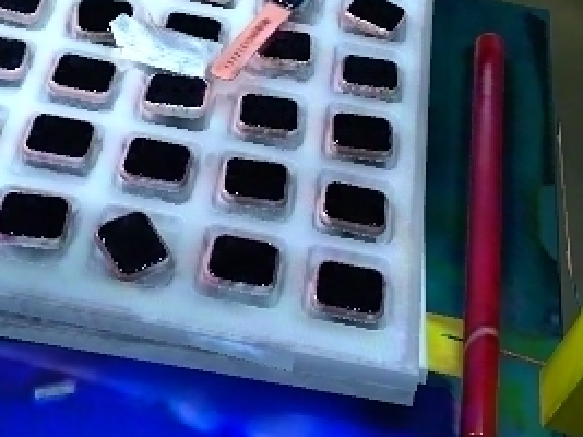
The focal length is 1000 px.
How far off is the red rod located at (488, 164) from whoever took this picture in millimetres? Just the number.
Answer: 712
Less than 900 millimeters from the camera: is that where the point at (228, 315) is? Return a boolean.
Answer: True
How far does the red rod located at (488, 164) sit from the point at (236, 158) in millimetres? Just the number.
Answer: 186
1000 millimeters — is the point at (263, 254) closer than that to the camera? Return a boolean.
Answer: True
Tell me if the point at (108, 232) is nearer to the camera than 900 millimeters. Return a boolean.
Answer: True
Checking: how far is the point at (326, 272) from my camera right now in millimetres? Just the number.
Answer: 603
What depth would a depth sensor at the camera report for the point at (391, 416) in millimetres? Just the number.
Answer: 609
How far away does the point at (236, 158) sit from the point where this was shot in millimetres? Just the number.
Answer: 648
